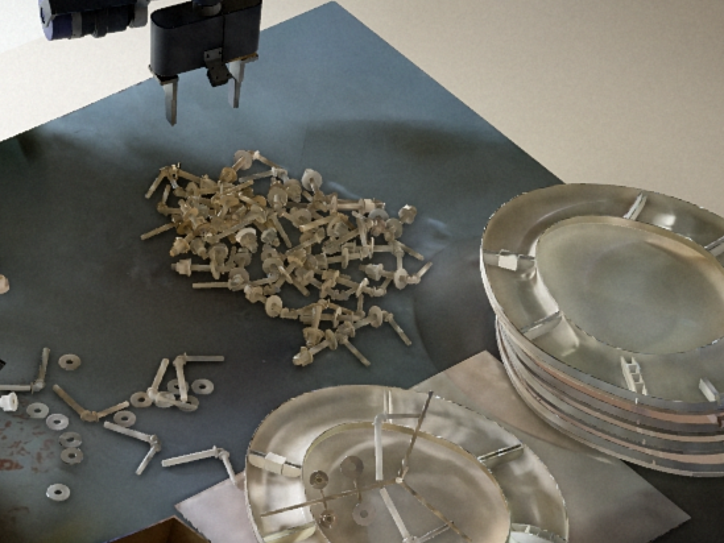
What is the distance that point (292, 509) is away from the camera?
162.42 inches

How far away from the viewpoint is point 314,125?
478.1cm

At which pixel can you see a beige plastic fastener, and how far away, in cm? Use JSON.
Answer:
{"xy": [406, 218], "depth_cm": 461.4}

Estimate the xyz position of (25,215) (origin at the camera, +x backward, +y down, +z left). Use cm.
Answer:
(-459.6, -7.8, 46.6)

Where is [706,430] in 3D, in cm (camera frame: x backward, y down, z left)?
(-421.0, 20.2, -43.7)

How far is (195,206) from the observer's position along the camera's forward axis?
4588 mm

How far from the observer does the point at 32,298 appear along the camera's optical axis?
446.6cm

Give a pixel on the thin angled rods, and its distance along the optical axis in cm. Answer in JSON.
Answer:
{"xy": [441, 515], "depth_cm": 413.1}

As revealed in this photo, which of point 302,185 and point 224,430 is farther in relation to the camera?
point 302,185

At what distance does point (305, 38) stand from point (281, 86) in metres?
0.122

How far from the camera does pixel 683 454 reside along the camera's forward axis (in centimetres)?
423.3

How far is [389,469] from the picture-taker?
13.929 ft

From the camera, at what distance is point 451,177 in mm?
4709

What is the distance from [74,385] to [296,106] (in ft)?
2.208

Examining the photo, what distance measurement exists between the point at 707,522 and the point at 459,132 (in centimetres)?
83.1

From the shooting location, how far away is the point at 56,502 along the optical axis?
4177 mm

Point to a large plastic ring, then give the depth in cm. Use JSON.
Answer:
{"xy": [590, 319], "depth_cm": 434.4}

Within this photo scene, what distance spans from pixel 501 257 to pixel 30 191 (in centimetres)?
69.9

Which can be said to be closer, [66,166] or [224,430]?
[224,430]
